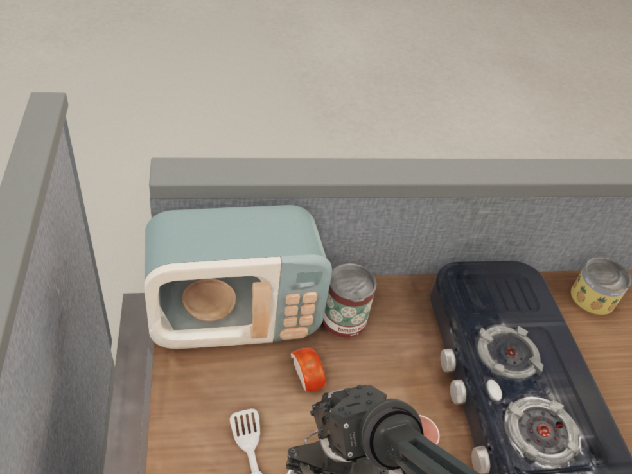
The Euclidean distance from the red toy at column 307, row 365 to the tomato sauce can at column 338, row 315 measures 0.08 meters.
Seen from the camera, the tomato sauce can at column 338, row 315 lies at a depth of 0.82 meters.
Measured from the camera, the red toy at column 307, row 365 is 0.77 meters away.
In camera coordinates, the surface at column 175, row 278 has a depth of 0.71 meters.
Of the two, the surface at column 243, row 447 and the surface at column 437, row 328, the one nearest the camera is the surface at column 243, row 447.
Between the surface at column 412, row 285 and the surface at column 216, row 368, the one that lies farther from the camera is the surface at column 412, row 285.
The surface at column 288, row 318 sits 0.80 meters from the camera.
